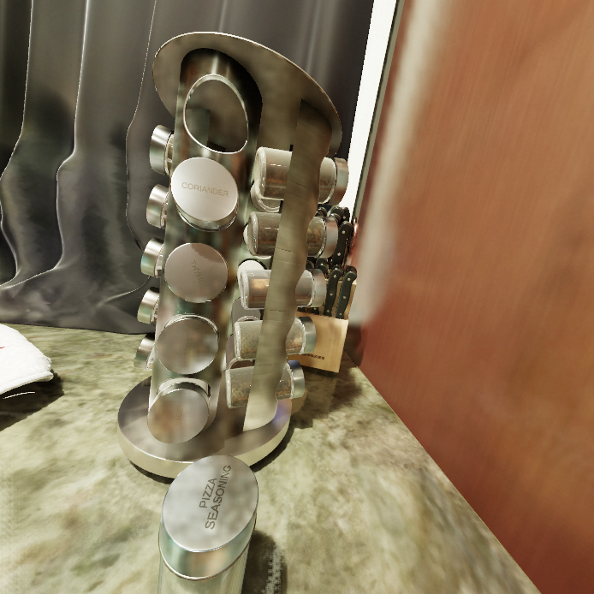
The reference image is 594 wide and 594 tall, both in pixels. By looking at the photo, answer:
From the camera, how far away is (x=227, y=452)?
18.5 cm

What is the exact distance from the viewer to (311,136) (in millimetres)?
188

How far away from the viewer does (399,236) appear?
418mm

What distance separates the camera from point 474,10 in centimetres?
33.0

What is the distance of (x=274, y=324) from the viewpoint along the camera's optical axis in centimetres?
20.6

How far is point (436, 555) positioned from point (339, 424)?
5.47 inches

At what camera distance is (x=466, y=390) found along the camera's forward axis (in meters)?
0.234

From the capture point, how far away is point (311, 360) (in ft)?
1.413

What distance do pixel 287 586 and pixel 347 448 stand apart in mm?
137

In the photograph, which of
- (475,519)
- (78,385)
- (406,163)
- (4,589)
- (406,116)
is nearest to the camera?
(4,589)

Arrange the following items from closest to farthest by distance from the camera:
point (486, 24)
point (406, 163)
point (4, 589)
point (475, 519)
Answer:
point (4, 589) → point (475, 519) → point (486, 24) → point (406, 163)

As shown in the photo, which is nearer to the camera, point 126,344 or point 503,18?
point 503,18

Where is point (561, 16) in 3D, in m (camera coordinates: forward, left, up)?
(0.217, -0.239, 0.255)

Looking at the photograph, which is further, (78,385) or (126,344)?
(126,344)

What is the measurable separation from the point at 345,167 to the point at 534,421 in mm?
270

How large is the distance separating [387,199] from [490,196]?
0.862 ft

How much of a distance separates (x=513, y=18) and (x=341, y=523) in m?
0.548

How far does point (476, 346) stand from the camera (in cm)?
23.4

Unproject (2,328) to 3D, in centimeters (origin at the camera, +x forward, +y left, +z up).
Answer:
(30.7, 44.8, -4.8)

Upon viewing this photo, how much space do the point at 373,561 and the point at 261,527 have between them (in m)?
0.085

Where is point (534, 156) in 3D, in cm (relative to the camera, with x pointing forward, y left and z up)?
(21.5, -22.0, 13.0)

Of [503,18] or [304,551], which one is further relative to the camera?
[503,18]

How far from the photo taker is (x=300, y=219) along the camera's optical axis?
0.653ft
